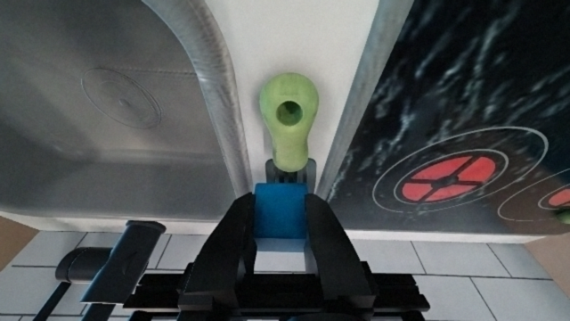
(1) quick q: the blue block located at (275, 207) farther from cam than the black cylinder located at (61, 270)? Reply YES or NO.
Solution: NO
(2) How much distance separates the camera from the green toy located at (283, 114), in inches?
Solution: 2.6 inches
(3) Estimate the true distance between the green toy located at (283, 114) and the blue block located at (275, 207). In inches, please.
Solution: 1.8 inches
(4) Please report the distance between the lens and pixel (126, 71). In inches, please.
Solution: 5.2 inches
(5) Say whether pixel (362, 71) is located less than 1.9 inches from the camera that shot this. Reply YES or NO.
Solution: NO
(6) what depth is pixel (5, 203) at
In inches, please.
Solution: 5.9 inches
(7) What is the distance between the camera and pixel (5, 226), in inches?
Solution: 6.9 inches
